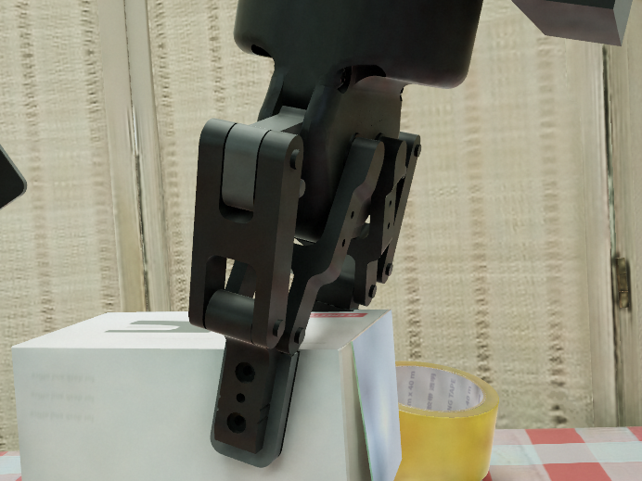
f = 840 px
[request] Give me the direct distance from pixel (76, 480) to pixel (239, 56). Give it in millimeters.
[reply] 601mm
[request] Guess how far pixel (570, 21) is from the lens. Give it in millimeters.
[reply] 235mm
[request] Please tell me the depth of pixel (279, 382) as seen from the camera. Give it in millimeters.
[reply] 250mm
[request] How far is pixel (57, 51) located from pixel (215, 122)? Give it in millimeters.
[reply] 715mm
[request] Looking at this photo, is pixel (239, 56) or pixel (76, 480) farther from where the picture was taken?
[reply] pixel (239, 56)
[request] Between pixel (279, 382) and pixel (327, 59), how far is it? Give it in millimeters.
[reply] 95mm
